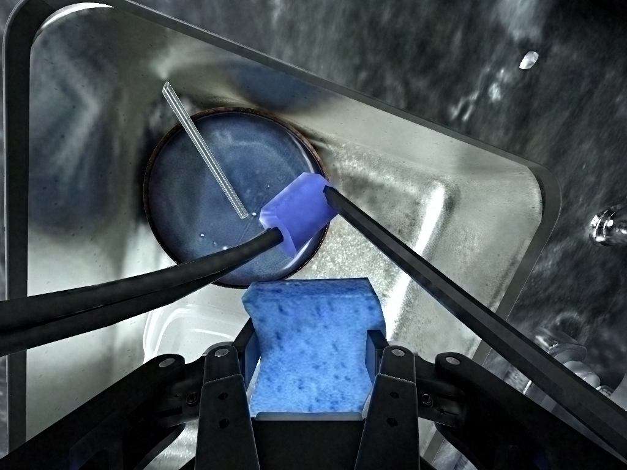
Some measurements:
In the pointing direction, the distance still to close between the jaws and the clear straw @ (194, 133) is 9.6 cm.
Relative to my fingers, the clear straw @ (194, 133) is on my left.
